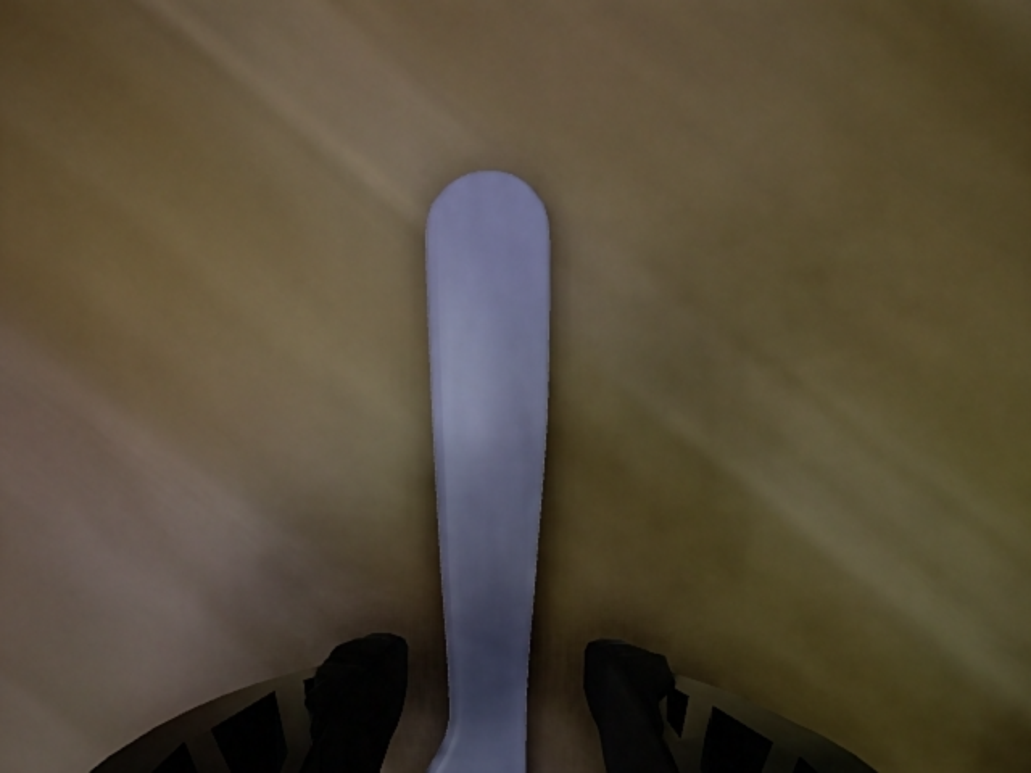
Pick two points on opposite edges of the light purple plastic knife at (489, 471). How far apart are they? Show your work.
Physical size ≈ 1.7 cm
Edge pixels: (435, 471), (544, 471)
Size in the image = 544 − 435 = 109 px
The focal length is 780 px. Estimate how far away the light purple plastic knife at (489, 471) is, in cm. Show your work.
Depth = focal length × physical size ÷ size in the image = 780 × 1.7 ÷ 109 = 12.2 cm
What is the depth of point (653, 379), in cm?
12.7
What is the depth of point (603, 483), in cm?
12.6
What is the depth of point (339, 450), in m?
0.12
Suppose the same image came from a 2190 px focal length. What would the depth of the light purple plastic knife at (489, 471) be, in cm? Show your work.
Depth = focal length × physical size ÷ size in the image = 2190 × 1.7 ÷ 109 = 34.2 cm
